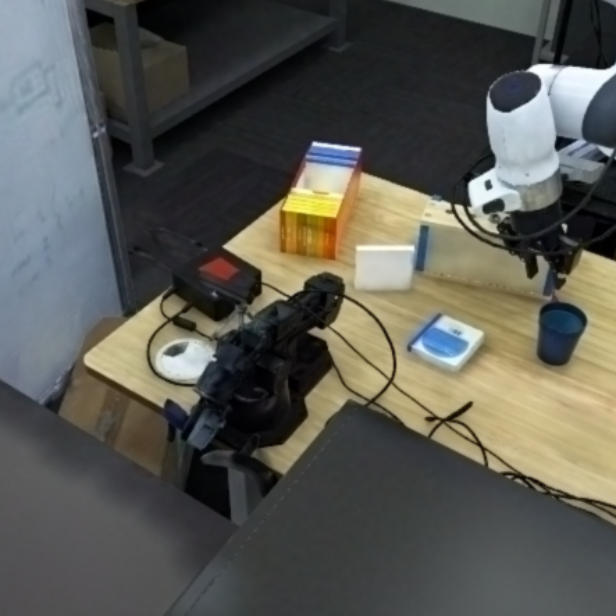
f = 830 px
The long colourful box @ column 326, row 238 appears at a camera distance of 1.51 metres.
The small white slab @ column 373, row 271 appears at a camera distance of 1.45 metres.
The spot at column 444, row 185 appears at a camera distance of 3.22 metres.
The short dark blue cup @ column 568, row 323 appears at a camera distance of 1.34 metres.
The spot at column 66, row 160 appears at a camera distance of 1.85 metres.
